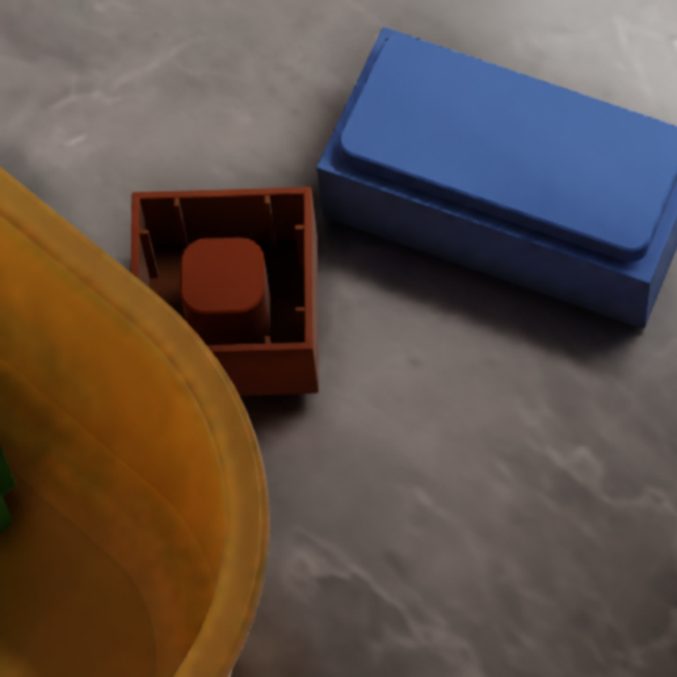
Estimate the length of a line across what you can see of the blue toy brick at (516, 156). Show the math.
Physical size ≈ 3.7 cm
Opposite edges: (476, 270), (543, 80)
Size in pixels = √((543 − 476)² + (270 − 80)²) = 201 px
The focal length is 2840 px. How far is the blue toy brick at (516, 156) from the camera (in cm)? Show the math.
Depth = focal length × physical size / size in pixels = 2840 × 3.7 / 201 = 52.3 cm
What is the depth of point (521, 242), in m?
0.50
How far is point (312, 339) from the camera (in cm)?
49.0
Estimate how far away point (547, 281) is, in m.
0.51
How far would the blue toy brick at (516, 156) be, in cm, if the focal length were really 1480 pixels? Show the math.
Depth = focal length × physical size / size in pixels = 1480 × 3.7 / 201 = 27.2 cm
